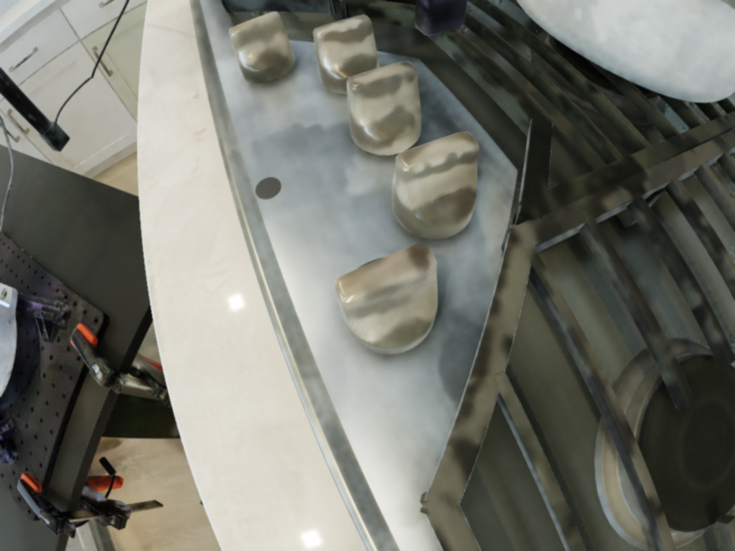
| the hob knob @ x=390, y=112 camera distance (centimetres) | 19.8 |
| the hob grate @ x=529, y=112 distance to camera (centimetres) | 16.8 |
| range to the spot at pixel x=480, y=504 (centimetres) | 14.1 |
